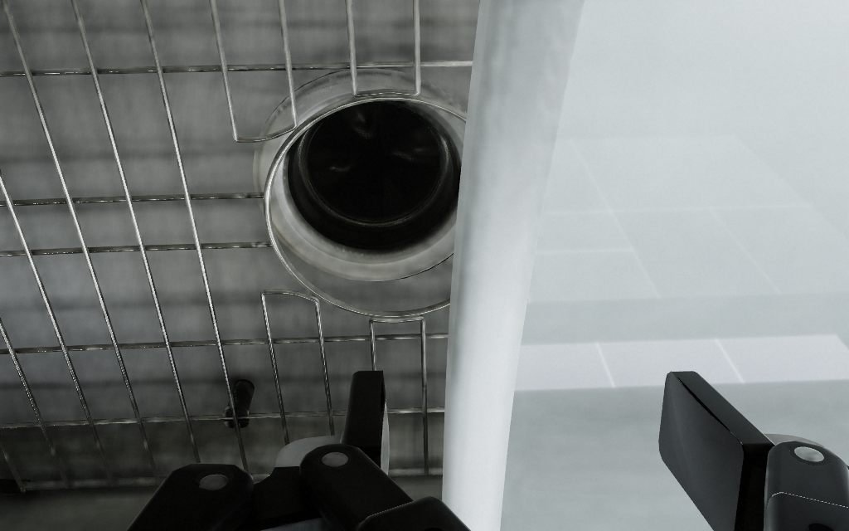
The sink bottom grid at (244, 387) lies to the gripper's left.
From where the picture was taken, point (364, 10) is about 0.313 m away.
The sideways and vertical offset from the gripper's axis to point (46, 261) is 0.213 m left and 0.019 m down.
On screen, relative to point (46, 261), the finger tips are lower.
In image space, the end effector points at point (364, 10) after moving up.
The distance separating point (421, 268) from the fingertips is 0.224 m.
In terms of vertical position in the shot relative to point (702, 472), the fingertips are further up.
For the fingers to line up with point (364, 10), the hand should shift 0.041 m left.
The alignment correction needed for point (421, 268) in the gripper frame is 0.014 m left and 0.026 m down.
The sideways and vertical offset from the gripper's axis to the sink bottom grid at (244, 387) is 0.117 m left and 0.101 m down.
